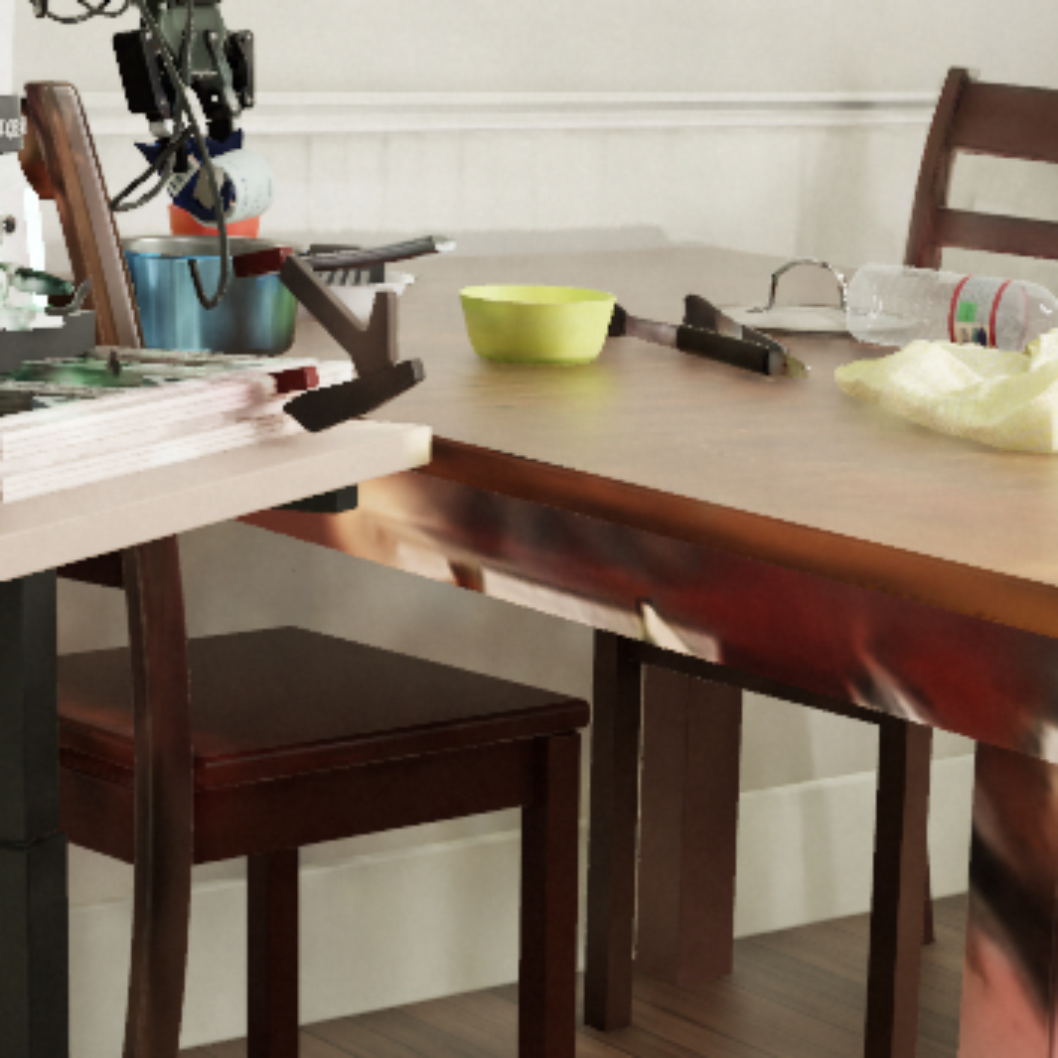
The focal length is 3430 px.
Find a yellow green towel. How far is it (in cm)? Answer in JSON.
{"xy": [1020, 406], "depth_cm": 226.8}
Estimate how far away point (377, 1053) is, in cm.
334.5
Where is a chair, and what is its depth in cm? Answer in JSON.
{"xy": [970, 120], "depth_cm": 354.2}
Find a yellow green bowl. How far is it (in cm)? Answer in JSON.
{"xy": [490, 311], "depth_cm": 257.5}
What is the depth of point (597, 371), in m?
2.577
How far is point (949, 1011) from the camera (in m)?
3.544
